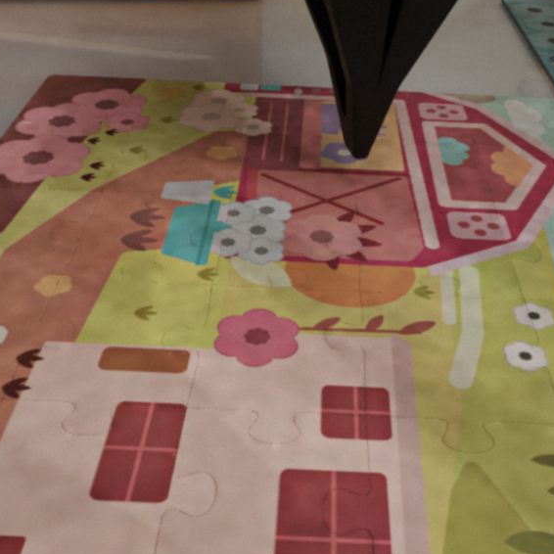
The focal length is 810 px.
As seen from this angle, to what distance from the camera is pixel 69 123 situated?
32.9 cm

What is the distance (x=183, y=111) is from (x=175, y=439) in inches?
7.28

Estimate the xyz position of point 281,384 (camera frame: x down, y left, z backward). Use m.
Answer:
(0.027, -0.001, -0.208)

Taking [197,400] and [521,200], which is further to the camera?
[521,200]

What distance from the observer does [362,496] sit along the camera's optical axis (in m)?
0.179

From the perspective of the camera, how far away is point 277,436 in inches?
7.61

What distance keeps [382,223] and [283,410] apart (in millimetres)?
94

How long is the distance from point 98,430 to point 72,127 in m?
0.168

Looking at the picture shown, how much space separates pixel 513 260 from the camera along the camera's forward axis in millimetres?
255

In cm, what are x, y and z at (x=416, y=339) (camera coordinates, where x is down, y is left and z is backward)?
(1.7, -3.8, -22.3)

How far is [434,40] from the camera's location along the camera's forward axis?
42.9 cm

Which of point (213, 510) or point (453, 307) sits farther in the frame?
point (453, 307)

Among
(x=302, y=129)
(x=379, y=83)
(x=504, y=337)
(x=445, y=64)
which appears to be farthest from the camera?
(x=445, y=64)

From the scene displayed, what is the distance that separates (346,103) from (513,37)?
0.686ft

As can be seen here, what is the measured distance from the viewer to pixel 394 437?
7.61 inches

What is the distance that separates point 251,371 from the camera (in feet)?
0.694

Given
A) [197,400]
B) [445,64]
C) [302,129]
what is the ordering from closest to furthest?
1. [197,400]
2. [302,129]
3. [445,64]

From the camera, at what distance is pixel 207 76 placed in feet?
1.248

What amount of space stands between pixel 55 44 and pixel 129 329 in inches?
9.35

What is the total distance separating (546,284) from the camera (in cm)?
24.5

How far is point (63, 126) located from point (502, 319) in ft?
0.631

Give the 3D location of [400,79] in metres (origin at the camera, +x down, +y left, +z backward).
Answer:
(-0.063, -0.040, -0.257)

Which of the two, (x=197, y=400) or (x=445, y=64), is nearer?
(x=197, y=400)
